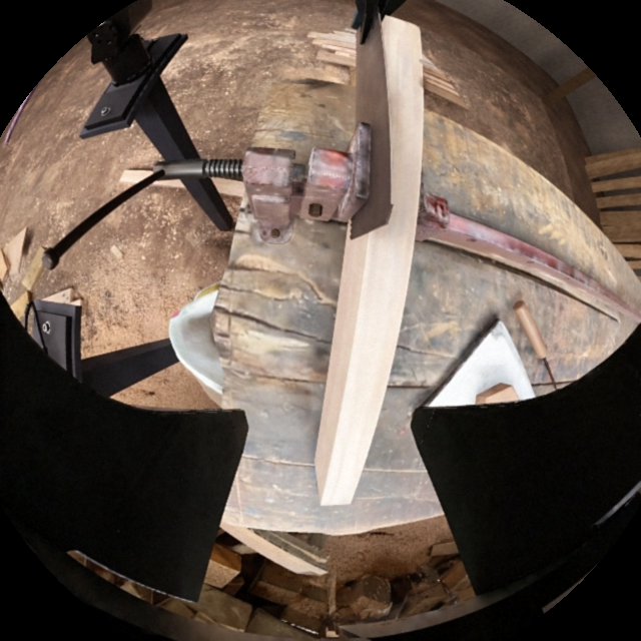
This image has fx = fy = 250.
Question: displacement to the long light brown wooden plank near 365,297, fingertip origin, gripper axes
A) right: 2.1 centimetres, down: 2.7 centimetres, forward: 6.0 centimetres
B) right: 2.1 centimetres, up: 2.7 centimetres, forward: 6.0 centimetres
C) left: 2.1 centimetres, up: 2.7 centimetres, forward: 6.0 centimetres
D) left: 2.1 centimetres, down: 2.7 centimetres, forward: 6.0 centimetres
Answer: B

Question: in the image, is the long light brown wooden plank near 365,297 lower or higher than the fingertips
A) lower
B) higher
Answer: B

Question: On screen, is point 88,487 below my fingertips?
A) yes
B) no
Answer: A

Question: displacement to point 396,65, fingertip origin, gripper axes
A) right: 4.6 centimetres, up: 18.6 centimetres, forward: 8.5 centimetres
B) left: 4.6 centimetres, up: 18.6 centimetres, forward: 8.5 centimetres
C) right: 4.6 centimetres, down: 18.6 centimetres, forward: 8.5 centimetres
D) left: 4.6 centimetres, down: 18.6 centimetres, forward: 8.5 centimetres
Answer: A

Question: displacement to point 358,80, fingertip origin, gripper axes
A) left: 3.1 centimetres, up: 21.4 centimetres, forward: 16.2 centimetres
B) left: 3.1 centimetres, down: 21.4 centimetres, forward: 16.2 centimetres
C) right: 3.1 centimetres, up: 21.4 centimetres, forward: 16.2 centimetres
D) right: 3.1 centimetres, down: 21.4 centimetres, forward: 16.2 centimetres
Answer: C

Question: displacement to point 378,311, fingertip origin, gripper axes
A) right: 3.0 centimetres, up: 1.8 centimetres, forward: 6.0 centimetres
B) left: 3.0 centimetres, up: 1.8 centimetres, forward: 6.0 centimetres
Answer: A

